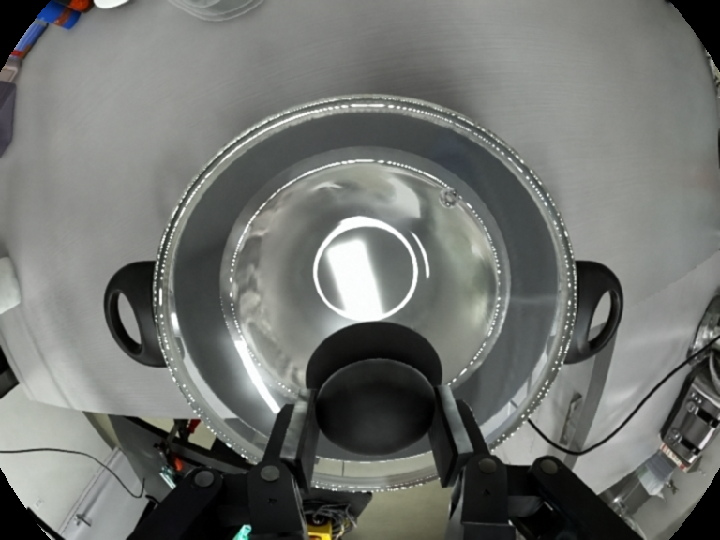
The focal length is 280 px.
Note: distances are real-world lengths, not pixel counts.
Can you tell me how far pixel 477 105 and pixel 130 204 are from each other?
36.3 centimetres

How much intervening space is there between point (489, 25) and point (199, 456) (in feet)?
2.540

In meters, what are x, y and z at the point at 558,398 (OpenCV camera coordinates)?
(0.474, 0.308, 0.511)

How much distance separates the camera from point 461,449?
6.9 cm

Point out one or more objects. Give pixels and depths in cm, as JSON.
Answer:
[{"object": "glass lid", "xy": [457, 292], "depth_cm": 10.9}]

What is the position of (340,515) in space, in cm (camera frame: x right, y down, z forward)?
(-4.0, 50.5, 42.8)

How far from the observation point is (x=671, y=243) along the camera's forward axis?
0.790 ft

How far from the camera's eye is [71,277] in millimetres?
256

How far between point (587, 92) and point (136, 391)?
70.9 centimetres

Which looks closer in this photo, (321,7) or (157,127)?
(321,7)

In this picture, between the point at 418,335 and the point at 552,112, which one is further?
the point at 552,112

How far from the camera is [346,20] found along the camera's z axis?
18.5 cm

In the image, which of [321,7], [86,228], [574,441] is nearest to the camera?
[321,7]

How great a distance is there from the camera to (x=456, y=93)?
20.6 centimetres

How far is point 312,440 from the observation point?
8.7 centimetres

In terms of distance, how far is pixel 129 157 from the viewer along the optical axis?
0.708ft

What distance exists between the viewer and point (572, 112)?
0.668 ft

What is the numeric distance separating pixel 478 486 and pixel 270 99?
10.96 inches
